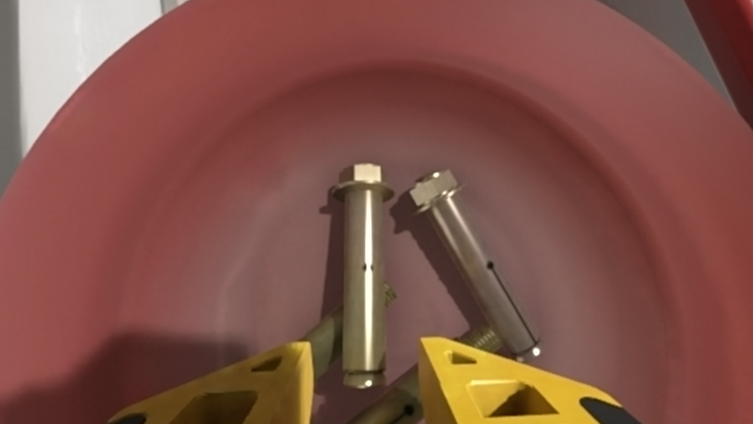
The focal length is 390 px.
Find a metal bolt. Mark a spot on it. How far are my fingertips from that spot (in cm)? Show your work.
Where the fingertips would meet: pixel (362, 359), depth: about 9.0 cm
Metal bolt: pixel (364, 219), depth: about 11.0 cm
Ahead = object depth - fingertip depth = 11.0 - 9.0 = 2.0 cm
Right of the fingertips: about 0.0 cm
Down from the fingertips: about -2.9 cm
Distance = sqrt(ahead^2 + right^2 + down^2) = sqrt(2.0^2 + 0.0^2 + (-2.9)^2) = 3.5 cm
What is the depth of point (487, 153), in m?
0.126
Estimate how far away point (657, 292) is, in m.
0.105
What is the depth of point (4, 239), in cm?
10.0
